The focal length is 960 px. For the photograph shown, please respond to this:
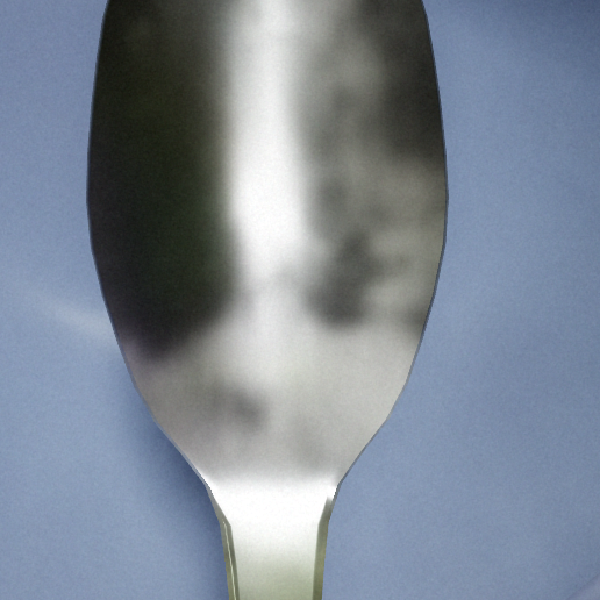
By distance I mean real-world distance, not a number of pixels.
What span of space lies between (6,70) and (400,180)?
0.308ft

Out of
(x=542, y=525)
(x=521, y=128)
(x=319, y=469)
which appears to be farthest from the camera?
(x=521, y=128)

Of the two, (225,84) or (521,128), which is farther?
(521,128)

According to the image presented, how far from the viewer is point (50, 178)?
0.16 meters

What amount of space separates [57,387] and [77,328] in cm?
1.1

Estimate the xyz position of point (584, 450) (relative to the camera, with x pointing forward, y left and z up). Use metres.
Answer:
(0.127, -0.037, -0.020)

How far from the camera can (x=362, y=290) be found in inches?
3.28

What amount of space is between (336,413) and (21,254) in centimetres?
9.7

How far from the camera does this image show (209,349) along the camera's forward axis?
8.2cm

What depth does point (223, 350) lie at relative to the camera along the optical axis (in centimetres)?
8.2

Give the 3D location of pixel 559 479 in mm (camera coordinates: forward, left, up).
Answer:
(127, -34, -23)

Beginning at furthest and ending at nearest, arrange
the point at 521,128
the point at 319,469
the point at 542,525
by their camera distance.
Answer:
1. the point at 521,128
2. the point at 542,525
3. the point at 319,469

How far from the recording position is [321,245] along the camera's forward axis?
85 mm

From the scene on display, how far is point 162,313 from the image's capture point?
81 mm

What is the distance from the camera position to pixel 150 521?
0.484 ft

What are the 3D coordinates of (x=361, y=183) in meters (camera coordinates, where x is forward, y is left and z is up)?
(0.085, -0.005, 0.010)

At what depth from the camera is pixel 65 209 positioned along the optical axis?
0.16 meters

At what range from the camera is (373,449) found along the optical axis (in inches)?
5.91

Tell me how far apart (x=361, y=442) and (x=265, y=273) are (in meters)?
0.02

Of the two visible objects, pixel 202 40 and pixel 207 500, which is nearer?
pixel 202 40

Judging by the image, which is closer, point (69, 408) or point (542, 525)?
point (542, 525)
